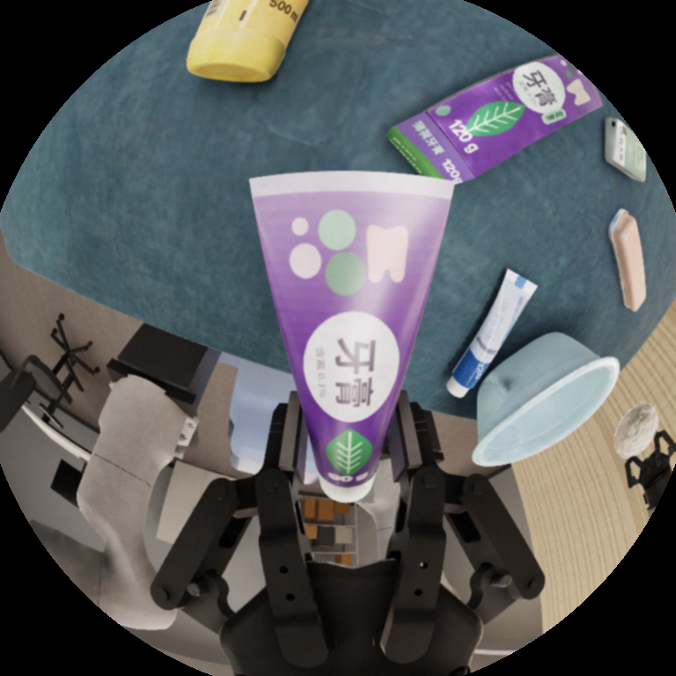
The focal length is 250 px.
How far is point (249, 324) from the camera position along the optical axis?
248 millimetres

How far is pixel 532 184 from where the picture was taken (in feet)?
0.472

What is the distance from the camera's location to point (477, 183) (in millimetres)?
154

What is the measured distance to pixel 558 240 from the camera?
0.174 metres

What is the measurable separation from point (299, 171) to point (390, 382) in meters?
0.166

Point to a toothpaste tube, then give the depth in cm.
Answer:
(351,261), 5.9 cm

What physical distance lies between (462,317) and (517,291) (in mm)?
67

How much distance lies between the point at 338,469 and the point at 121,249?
0.942ft

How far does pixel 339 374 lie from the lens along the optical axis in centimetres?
7.2

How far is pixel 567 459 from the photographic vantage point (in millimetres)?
641

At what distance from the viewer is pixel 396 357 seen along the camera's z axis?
0.072 meters

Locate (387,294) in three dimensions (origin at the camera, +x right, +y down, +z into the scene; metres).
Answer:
(0.013, -0.011, 0.063)

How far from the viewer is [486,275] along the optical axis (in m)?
0.208

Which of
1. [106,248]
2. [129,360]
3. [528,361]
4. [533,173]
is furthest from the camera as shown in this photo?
[129,360]

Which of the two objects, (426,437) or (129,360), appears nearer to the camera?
(426,437)

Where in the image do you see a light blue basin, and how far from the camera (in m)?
(523, 407), 0.197 m

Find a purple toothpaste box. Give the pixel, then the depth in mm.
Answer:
(509,121), 91 mm

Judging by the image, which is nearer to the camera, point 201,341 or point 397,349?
point 397,349

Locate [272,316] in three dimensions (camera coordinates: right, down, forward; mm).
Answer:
(-66, -22, 242)

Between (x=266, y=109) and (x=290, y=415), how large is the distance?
0.659 ft
